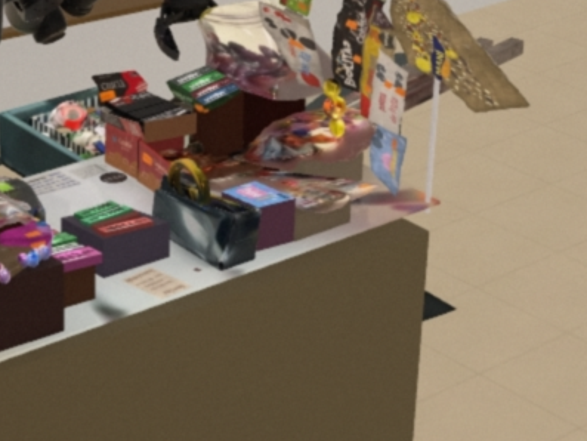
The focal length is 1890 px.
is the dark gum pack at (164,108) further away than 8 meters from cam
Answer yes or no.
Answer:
No.
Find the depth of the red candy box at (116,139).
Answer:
3.44 meters.
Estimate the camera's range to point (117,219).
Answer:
3.13 meters.
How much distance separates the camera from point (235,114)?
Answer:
3.39 meters.
